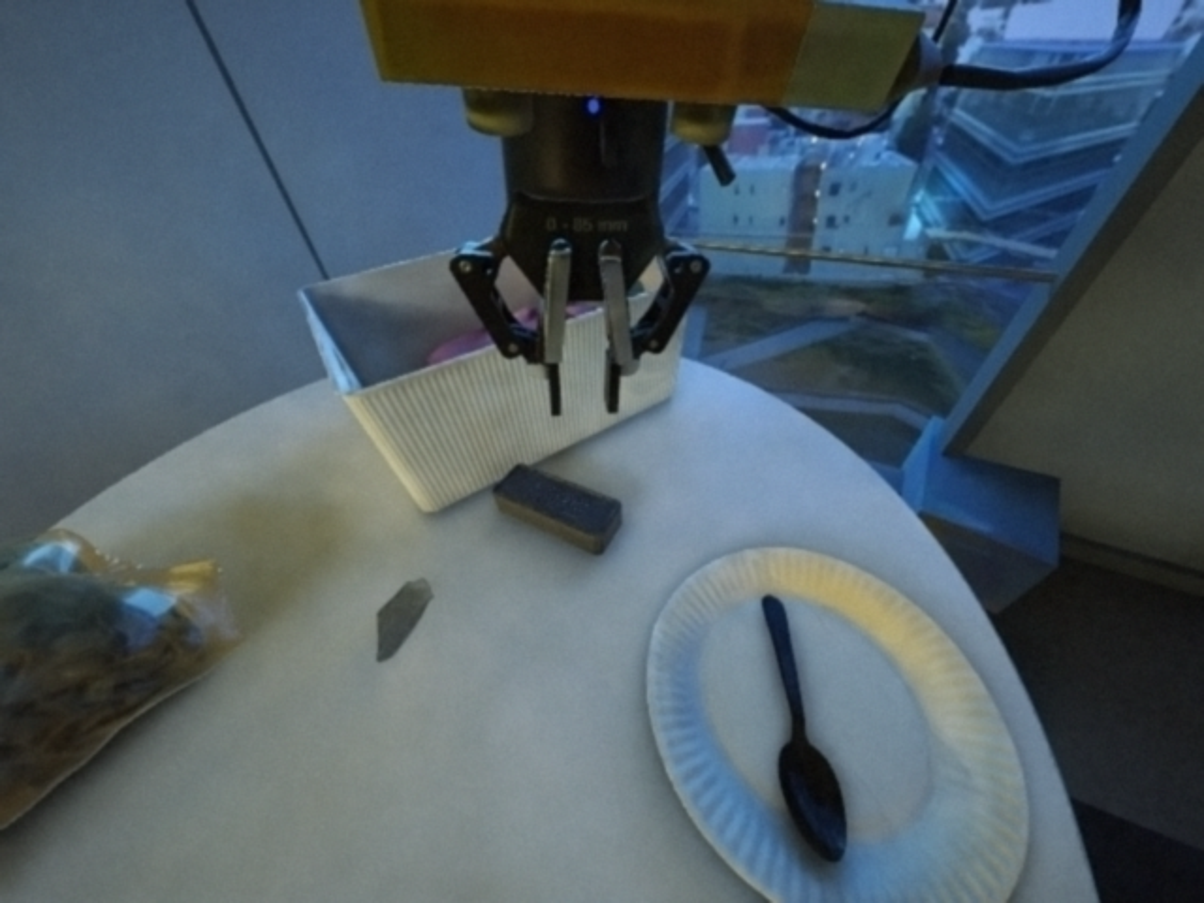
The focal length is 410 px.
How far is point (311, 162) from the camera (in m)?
0.77
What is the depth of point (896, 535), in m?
0.38
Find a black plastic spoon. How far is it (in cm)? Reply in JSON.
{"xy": [819, 813], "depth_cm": 23.7}
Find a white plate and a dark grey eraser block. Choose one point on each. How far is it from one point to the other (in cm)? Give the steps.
White plate: at (947, 809), depth ~ 23.6 cm
Dark grey eraser block: at (533, 501), depth ~ 39.7 cm
Offset in the image plane ~ 31.0 cm
Depth offset = 39.7 - 23.6 = 16.1 cm
Straight-line distance = sqrt(offset in the image plane**2 + depth offset**2) = sqrt(31.0**2 + 16.1**2) = 34.9 cm
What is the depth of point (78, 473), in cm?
62.7
